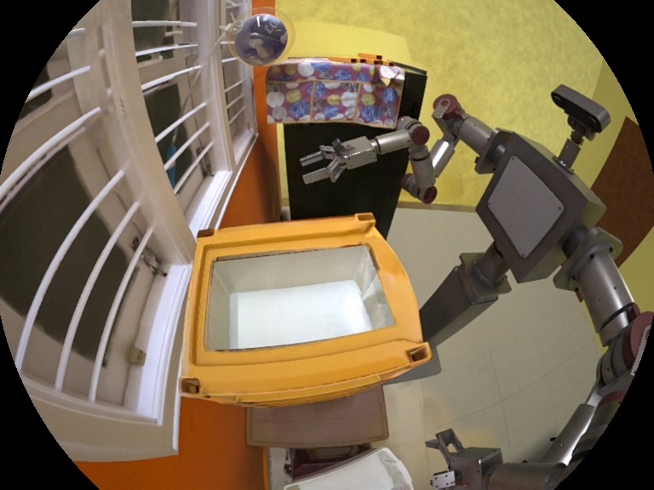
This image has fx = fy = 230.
the spot at (329, 181)/the purple balloon at (264, 37) farther from lens - the spot at (329, 181)
farther of the spot at (328, 190) and the spot at (388, 136) - the spot at (328, 190)
farther item, the spot at (260, 307) vs the spot at (196, 313) - the spot at (260, 307)
the purple balloon at (264, 37) → the spot at (291, 267) length - 657mm
nearer of the spot at (291, 267) and the spot at (308, 99) - the spot at (291, 267)
the spot at (329, 181) / the spot at (388, 136) distance - 570mm
